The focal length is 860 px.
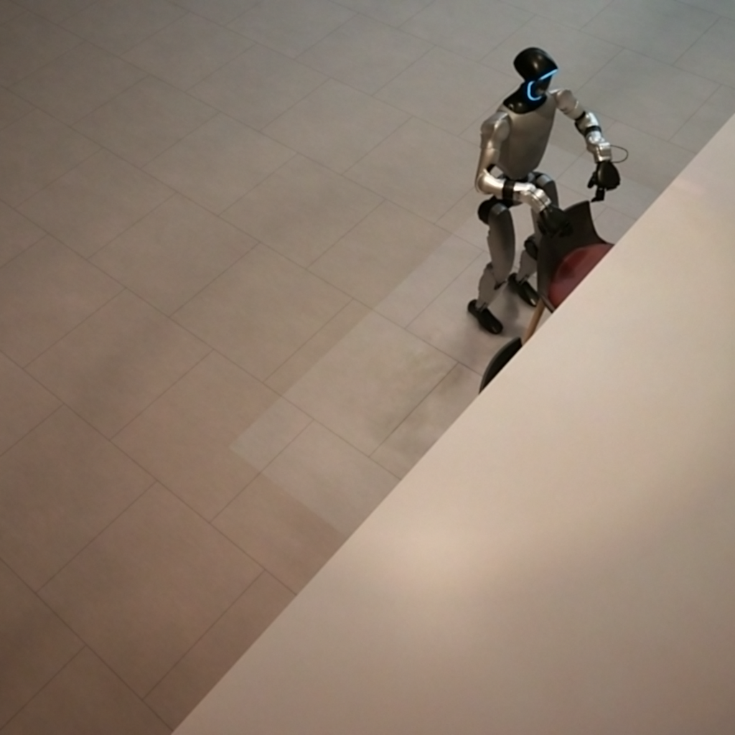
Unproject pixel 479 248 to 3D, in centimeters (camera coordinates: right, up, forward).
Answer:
(53.2, 56.2, 405.2)

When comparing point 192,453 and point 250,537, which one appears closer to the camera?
point 250,537

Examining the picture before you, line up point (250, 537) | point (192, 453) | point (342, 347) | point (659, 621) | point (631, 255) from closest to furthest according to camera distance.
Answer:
point (659, 621) < point (631, 255) < point (250, 537) < point (192, 453) < point (342, 347)

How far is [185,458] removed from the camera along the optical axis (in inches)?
135.97

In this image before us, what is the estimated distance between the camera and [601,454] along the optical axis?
7.765 feet

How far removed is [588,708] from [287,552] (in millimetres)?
1460

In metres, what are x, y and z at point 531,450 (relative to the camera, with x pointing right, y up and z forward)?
(0.457, -0.231, 2.387)

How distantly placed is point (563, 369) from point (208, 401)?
1.653 metres

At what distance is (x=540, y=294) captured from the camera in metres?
3.068

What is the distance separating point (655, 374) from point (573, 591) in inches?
28.98

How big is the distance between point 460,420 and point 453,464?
0.149 metres

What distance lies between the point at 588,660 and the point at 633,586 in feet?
0.745

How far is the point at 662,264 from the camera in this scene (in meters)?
2.772

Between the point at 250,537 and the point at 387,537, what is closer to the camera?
the point at 387,537

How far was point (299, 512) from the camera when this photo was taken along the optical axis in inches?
129.08

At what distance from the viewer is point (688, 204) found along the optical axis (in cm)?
292.7

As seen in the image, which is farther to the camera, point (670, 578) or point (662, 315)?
point (662, 315)

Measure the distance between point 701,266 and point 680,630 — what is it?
4.018 ft

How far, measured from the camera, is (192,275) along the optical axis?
4.054 m

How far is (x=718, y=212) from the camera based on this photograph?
2.896 m

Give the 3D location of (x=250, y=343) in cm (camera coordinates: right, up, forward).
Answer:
(-51.6, 10.6, 378.9)

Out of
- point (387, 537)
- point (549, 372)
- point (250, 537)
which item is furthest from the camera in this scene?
point (250, 537)

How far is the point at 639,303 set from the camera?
2.681 m
